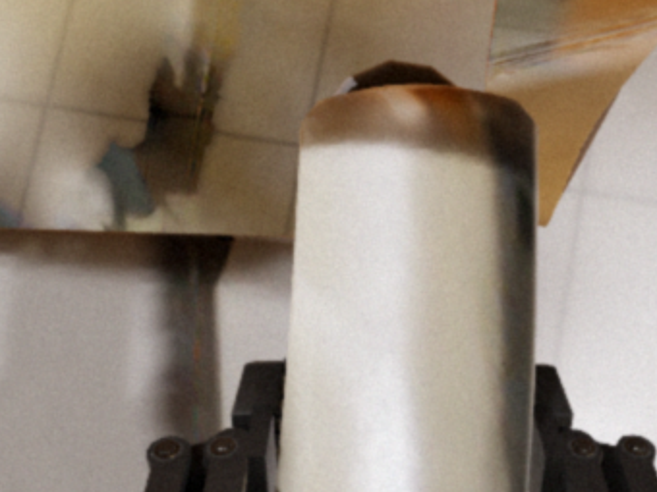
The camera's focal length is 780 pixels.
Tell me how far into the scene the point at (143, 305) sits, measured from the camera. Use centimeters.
The depth is 37.2 centimeters.
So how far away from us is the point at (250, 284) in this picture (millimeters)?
I'd estimate 362 millimeters.
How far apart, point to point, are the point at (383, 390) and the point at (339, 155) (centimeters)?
It's about 4.4 centimeters.
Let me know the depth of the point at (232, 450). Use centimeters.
Close to 14.6 centimeters.
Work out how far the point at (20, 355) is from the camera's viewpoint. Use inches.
Estimated at 15.1 inches.
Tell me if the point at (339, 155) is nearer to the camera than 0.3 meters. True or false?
True
